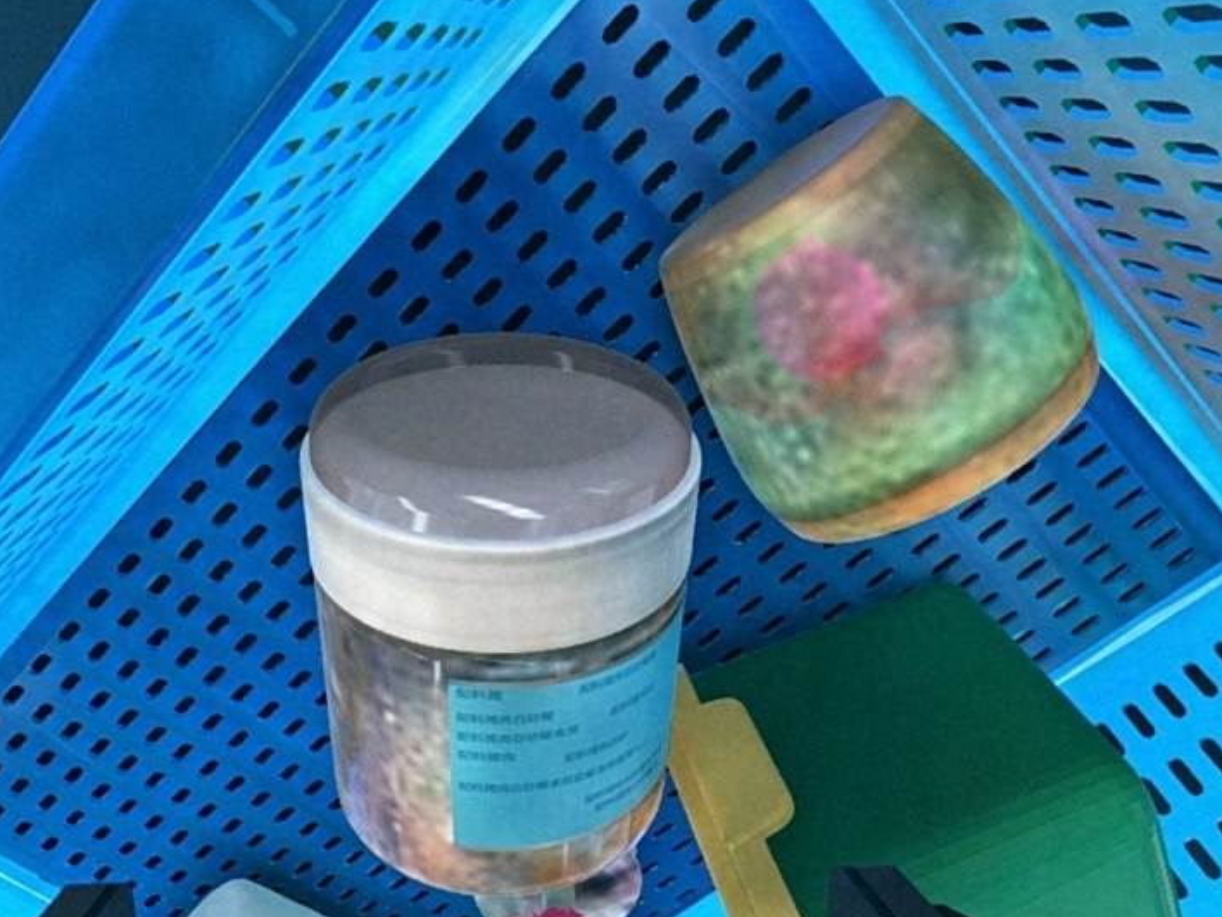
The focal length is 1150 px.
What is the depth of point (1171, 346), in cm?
21.0
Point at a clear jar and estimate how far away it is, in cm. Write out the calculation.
Position in the image: (585, 781)
Edges: (331, 736), (669, 734)
Size in the image = sqrt((669 - 331)**2 + (736 - 734)**2) = 338 px
Actual size ~ 6.1 cm
Distance from the camera = focal length * actual size / size in the image = 1150 * 6.1 / 338 = 20.8 cm
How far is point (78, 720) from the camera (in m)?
0.271
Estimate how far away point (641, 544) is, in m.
0.174
